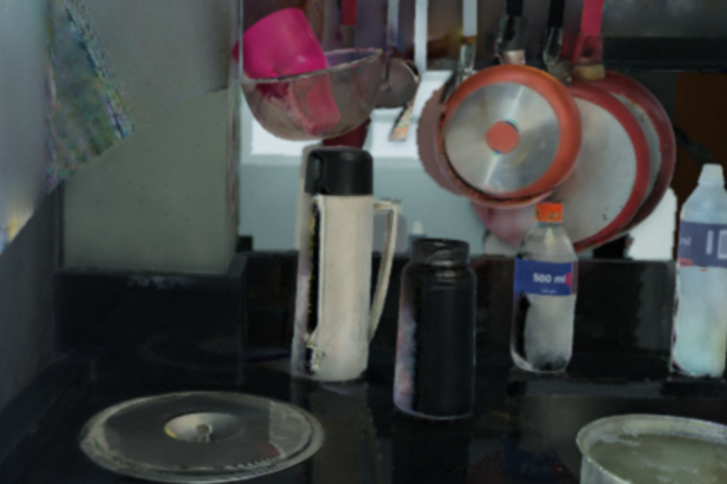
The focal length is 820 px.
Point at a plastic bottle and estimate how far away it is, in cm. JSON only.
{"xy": [692, 337], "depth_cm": 95.3}
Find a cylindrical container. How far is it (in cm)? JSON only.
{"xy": [442, 315], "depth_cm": 78.3}
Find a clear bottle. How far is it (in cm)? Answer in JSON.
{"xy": [541, 318], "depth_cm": 94.1}
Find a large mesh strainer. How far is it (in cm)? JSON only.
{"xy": [313, 114], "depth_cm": 85.2}
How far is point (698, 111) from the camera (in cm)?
101.8
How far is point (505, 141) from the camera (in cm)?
91.7
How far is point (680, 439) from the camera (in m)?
0.862
